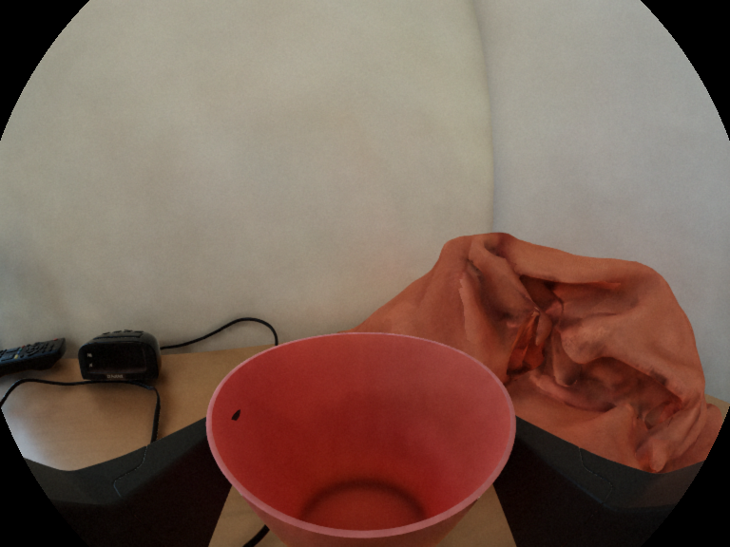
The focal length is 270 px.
- distance from camera to the point at (204, 233): 266 mm.
- the red cup at (301, 431) camera depth: 93 mm.
- d(the point at (412, 151), the red cup at (301, 431)): 382 mm.
- viewer distance to the point at (387, 239): 378 mm.
- nearer of the point at (412, 151) and the black cable at (154, 434): The black cable at (154, 434).
- the point at (361, 69) distance from viewpoint: 306 mm.
- the point at (556, 350) or the point at (188, 341) nearer camera: The point at (556, 350).
- d(the black cable at (154, 434), the point at (188, 341)): 168 mm.
